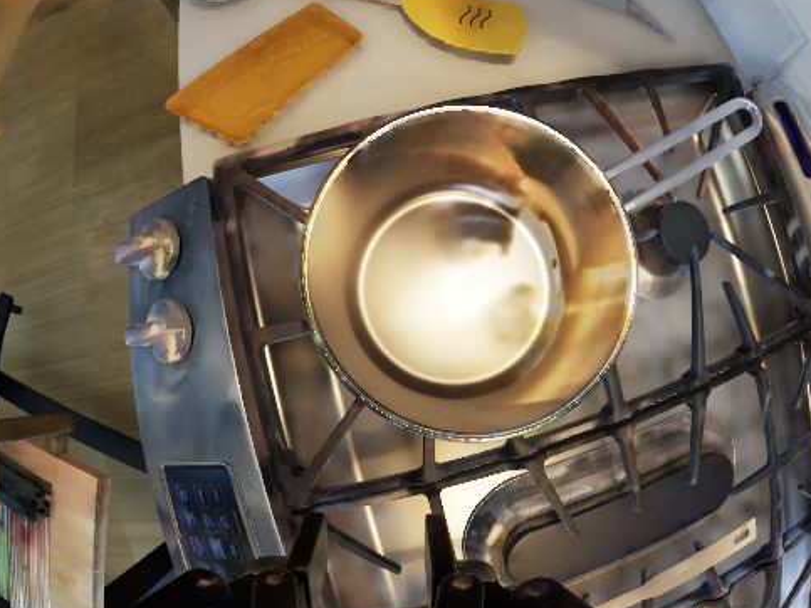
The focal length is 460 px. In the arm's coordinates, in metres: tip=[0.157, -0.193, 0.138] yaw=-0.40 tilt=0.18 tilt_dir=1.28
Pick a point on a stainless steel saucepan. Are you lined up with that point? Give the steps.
Stainless steel saucepan: pixel (455, 293)
Where the gripper would land: (391, 427)
Gap right in the image: about 0.046 m
Gap up in the image: about 0.106 m
Image right, in the arm's axes = (cos(yaw), sin(yaw)) = (cos(-0.40), sin(-0.40)) = (0.921, -0.389)
Image up, in the arm's axes = (-sin(yaw), cos(yaw)) = (0.389, 0.921)
Move = gap right * image right + gap up * image up = 0.046 * (0.921, -0.389) + 0.106 * (0.389, 0.921) = (0.084, 0.080) m
Target = tip + move = (0.157, -0.193) + (0.084, 0.080) = (0.241, -0.113) m
Length of the move = sqrt(0.084^2 + 0.080^2) = 0.116 m
Lined up (within 0.02 m)? 0.116 >= 0.02, so no
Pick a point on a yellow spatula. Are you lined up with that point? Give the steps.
Yellow spatula: pixel (497, 27)
Where the gripper would land: (391, 427)
Gap right in the image: about 0.101 m
Gap up in the image: about 0.352 m
Image right, in the arm's axes = (cos(yaw), sin(yaw)) = (cos(-0.40), sin(-0.40)) = (0.921, -0.389)
Image up, in the arm's axes = (-sin(yaw), cos(yaw)) = (0.389, 0.921)
Move = gap right * image right + gap up * image up = 0.101 * (0.921, -0.389) + 0.352 * (0.389, 0.921) = (0.230, 0.285) m
Target = tip + move = (0.157, -0.193) + (0.230, 0.285) = (0.387, 0.092) m
Length of the move = sqrt(0.230^2 + 0.285^2) = 0.366 m
Lined up (within 0.02 m)? 0.366 >= 0.02, so no
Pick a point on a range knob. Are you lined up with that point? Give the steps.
Range knob: pixel (167, 244)
Where the gripper would land: (391, 427)
Gap right in the image: about -0.176 m
Gap up in the image: about 0.145 m
Image right, in the arm's axes = (cos(yaw), sin(yaw)) = (cos(-0.40), sin(-0.40)) = (0.921, -0.389)
Image up, in the arm's axes = (-sin(yaw), cos(yaw)) = (0.389, 0.921)
Move = gap right * image right + gap up * image up = -0.176 * (0.921, -0.389) + 0.145 * (0.389, 0.921) = (-0.106, 0.202) m
Target = tip + move = (0.157, -0.193) + (-0.106, 0.202) = (0.051, 0.009) m
Length of the move = sqrt((-0.106)^2 + 0.202^2) = 0.228 m
Lined up (within 0.02 m)? 0.228 >= 0.02, so no
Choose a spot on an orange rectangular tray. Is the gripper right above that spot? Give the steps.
Orange rectangular tray: pixel (251, 86)
Where the gripper would land: (391, 427)
Gap right in the image: about -0.132 m
Gap up in the image: about 0.307 m
Image right, in the arm's axes = (cos(yaw), sin(yaw)) = (cos(-0.40), sin(-0.40)) = (0.921, -0.389)
Image up, in the arm's axes = (-sin(yaw), cos(yaw)) = (0.389, 0.921)
Move = gap right * image right + gap up * image up = -0.132 * (0.921, -0.389) + 0.307 * (0.389, 0.921) = (-0.002, 0.334) m
Target = tip + move = (0.157, -0.193) + (-0.002, 0.334) = (0.155, 0.141) m
Length of the move = sqrt((-0.002)^2 + 0.334^2) = 0.334 m
Lined up (within 0.02 m)? 0.334 >= 0.02, so no
